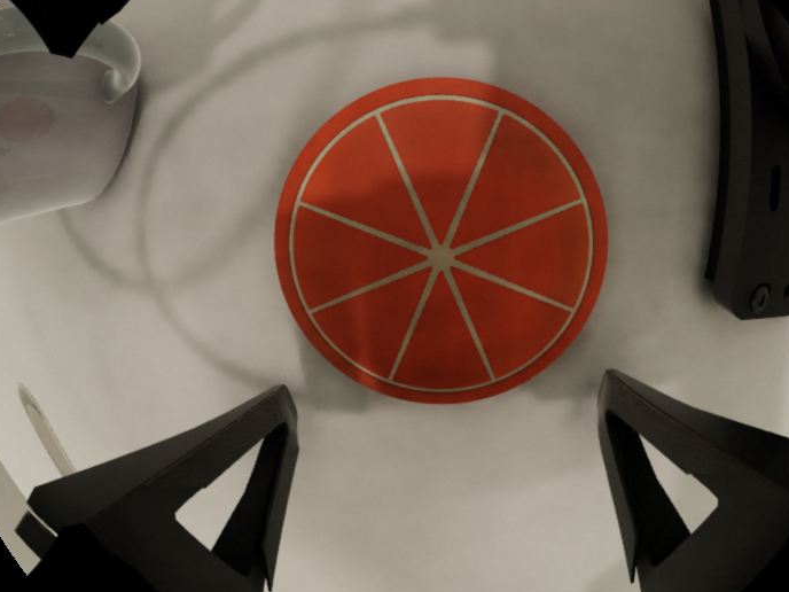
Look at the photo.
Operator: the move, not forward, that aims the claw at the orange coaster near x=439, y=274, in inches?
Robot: The move is 0.0 inches left and 1.3 inches up.
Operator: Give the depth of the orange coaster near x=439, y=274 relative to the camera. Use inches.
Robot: 3.9 inches from the camera.
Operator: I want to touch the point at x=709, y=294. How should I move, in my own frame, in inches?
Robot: To get to the point at x=709, y=294: 3.9 inches right, 1.0 inches up and 0.7 inches forward.
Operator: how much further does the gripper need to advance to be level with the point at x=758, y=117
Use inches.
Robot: 0.3 inches forward.
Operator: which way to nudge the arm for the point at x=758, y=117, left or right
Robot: I'd say right.
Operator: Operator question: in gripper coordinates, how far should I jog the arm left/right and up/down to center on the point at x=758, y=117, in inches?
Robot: The in-plane displacement from the gripper axis to the point at x=758, y=117 amounts to 3.8 inches right and 3.5 inches up.
